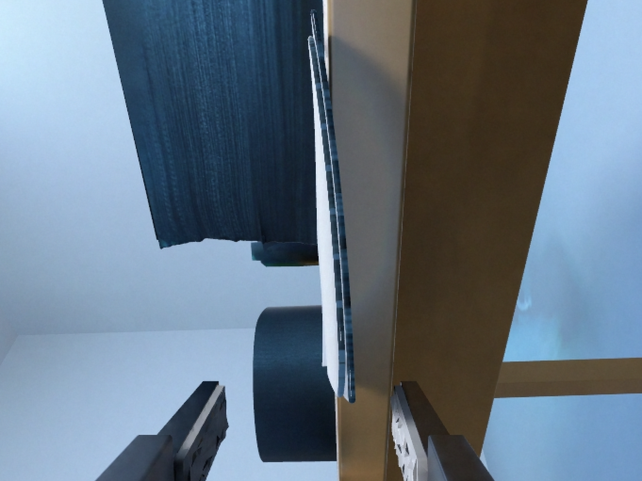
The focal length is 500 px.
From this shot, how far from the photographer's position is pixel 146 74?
1.480ft

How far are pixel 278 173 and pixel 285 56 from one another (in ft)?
0.375

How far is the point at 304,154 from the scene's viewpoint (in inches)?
19.31

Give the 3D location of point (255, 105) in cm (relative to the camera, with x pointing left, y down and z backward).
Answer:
(6.1, -12.7, -46.6)

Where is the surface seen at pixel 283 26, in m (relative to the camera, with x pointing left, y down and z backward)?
(0.033, -0.186, -0.429)

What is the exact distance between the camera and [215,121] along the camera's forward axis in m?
0.474

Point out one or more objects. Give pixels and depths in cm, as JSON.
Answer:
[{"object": "dark strip", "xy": [339, 300], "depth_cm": 11.2}]

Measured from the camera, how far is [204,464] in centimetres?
11.6

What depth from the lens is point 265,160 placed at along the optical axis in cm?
49.5

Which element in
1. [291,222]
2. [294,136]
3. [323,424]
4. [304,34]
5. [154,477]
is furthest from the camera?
[323,424]

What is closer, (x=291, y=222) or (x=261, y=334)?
(x=291, y=222)

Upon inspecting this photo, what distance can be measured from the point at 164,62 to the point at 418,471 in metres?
0.434

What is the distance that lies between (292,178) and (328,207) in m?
0.390

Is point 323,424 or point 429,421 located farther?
point 323,424

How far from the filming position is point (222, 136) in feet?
1.582

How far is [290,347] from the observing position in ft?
1.933

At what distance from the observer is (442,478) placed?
0.280 feet

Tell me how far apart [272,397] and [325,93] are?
19.62 inches
